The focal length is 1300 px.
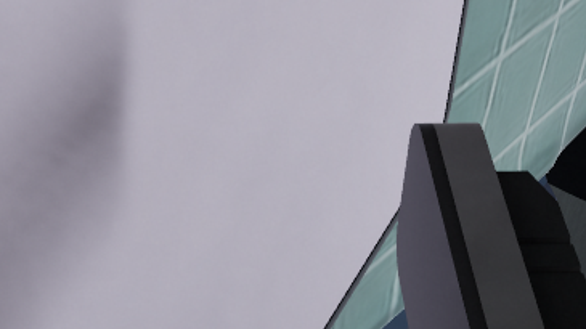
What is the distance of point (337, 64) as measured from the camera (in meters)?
0.259

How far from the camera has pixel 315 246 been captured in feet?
0.946

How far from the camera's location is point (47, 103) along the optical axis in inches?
6.03

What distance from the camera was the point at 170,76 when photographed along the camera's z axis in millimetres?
185

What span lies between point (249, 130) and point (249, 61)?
16mm

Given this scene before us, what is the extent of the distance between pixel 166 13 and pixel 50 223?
0.033 m

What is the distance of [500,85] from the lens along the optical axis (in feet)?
1.357

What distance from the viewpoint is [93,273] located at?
18.2 cm

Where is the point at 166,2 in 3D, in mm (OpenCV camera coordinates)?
(-17, -22, 175)

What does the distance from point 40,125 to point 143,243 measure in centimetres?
4.6

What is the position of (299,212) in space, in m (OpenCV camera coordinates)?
(0.001, 0.010, 0.268)

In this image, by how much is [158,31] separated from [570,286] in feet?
0.236

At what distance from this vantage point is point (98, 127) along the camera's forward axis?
0.168m

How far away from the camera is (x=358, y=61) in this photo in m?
0.272

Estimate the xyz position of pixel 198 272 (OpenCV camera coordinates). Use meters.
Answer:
(-0.016, 0.018, 0.223)

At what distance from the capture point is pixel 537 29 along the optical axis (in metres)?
0.419
